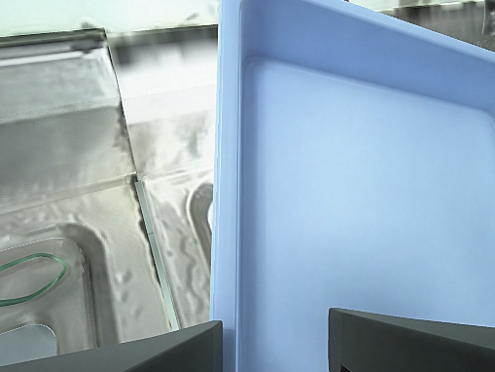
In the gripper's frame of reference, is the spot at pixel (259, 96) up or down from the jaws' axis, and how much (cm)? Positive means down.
-6.7
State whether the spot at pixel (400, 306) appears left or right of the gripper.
right
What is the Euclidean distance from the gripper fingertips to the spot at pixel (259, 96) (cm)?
9.5
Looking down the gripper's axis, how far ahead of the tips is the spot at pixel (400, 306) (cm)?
6.9
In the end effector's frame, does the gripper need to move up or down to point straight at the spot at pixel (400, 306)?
down
